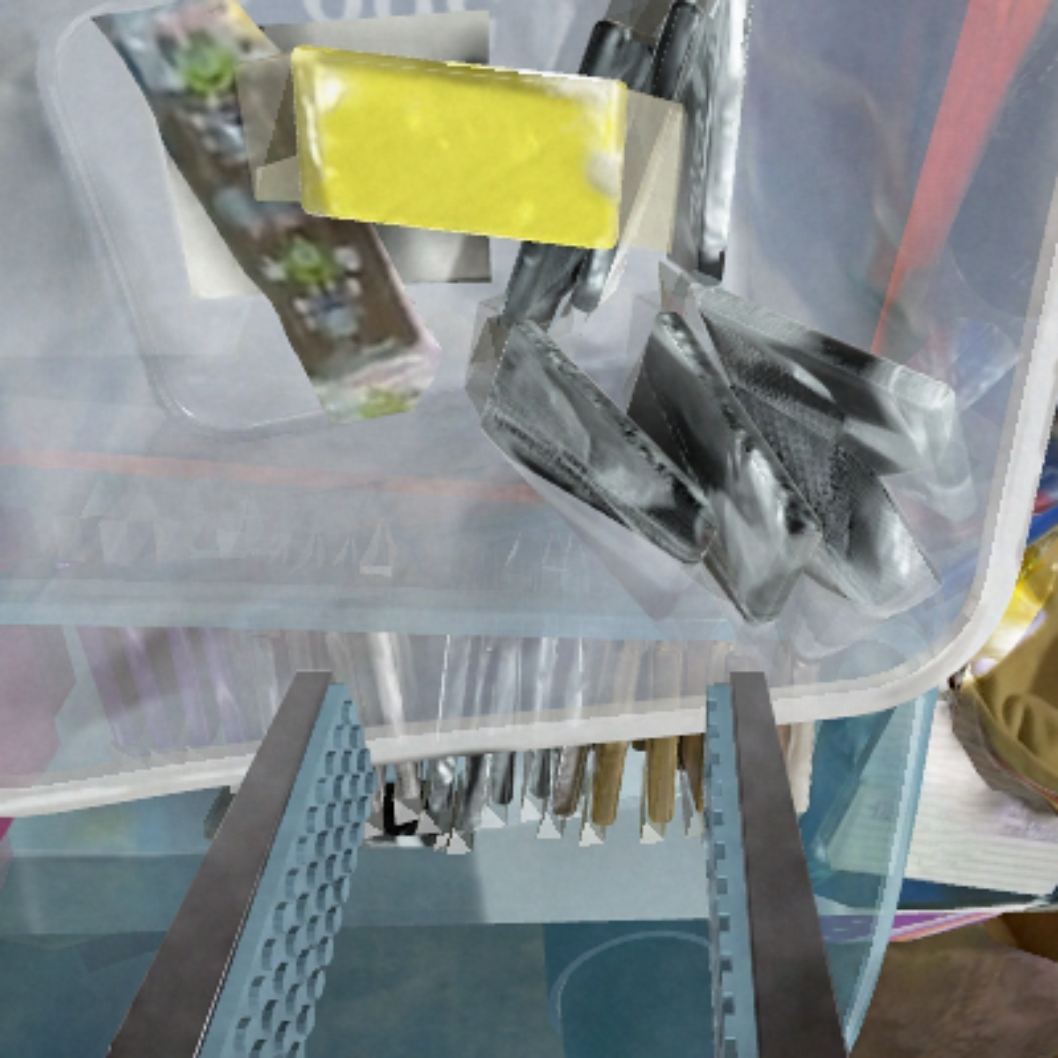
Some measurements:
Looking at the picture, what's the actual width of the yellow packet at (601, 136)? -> 3.2 cm
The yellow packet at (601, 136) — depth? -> 19.1 cm
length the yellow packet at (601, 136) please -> 9.2 cm
